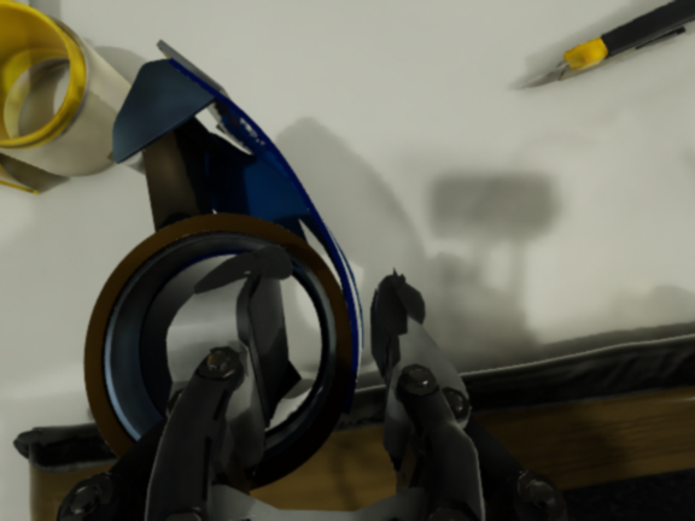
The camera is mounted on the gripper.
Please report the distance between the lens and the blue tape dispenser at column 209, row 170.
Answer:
175 mm
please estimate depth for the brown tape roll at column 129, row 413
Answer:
113 mm
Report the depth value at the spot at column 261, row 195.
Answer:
171 mm
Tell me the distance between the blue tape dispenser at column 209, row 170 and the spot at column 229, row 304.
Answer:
115 mm
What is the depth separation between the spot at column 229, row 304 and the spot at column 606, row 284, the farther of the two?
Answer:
145 mm
